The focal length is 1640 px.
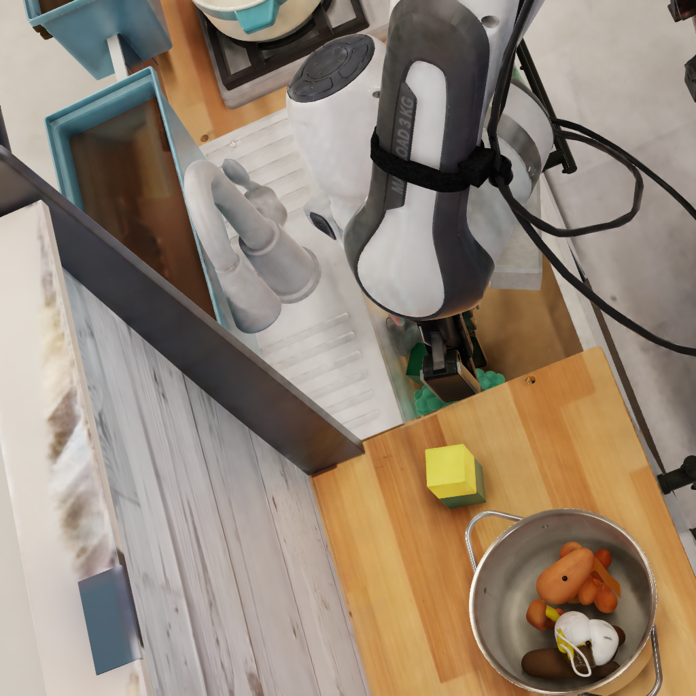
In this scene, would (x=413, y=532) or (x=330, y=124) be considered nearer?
(x=330, y=124)

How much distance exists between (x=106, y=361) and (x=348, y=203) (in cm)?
27.5

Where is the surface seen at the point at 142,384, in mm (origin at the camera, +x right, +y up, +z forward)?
(-124, -22, 989)

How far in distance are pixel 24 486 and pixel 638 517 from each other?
525 mm

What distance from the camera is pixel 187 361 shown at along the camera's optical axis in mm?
1069

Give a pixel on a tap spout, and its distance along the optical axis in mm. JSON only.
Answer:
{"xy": [241, 296], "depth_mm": 1167}

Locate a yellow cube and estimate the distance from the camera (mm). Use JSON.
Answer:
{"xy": [454, 476], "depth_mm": 1170}

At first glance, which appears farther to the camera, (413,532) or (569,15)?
(569,15)

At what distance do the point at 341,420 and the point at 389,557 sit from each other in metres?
0.121

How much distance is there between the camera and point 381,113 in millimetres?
964

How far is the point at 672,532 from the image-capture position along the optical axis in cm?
116.1

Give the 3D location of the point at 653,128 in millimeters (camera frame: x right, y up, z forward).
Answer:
(363, 261, 1945)

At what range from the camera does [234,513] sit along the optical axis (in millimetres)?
1059

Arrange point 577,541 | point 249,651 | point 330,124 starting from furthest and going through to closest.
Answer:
1. point 577,541
2. point 330,124
3. point 249,651

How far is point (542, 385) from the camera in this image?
1238 millimetres

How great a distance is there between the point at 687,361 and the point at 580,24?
0.477 meters

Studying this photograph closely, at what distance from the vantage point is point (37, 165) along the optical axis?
225.1 centimetres

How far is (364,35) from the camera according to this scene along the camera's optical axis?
43.88 inches

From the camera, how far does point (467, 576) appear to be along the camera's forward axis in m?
1.201

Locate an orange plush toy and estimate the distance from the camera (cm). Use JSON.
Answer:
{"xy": [560, 585], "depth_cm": 111.0}
